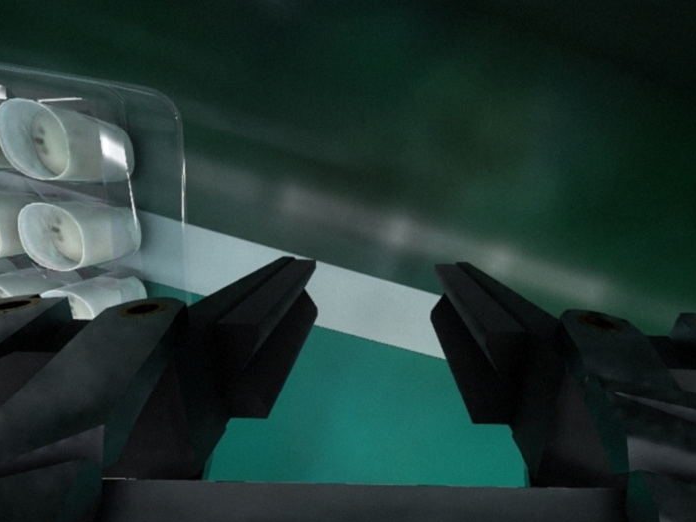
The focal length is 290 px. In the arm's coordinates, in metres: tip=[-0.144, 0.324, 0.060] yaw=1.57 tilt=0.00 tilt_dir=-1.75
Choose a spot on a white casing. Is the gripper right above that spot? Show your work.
White casing: pixel (58, 156)
Going straight down, the gripper lands at: (376, 252)
Offset right in the image ≈ -0.143 m
Offset up in the image ≈ 0.045 m
Image right, in the arm's axes = (cos(yaw), sin(yaw)) = (cos(1.57), sin(1.57)) = (0.001, 1.000)
Image up, in the arm's axes = (-sin(yaw), cos(yaw)) = (-1.000, 0.001)
Move = offset right × image right + offset up × image up = -0.143 × (0.001, 1.000) + 0.045 × (-1.000, 0.001) = (-0.045, -0.143) m
Goal = tip + move = (-0.144, 0.324) + (-0.045, -0.143) = (-0.189, 0.181) m
Distance to move = √((-0.045)² + (-0.143)²) = 0.150 m
Lined up (within 0.02 m)? 0.150 ≥ 0.02, so no
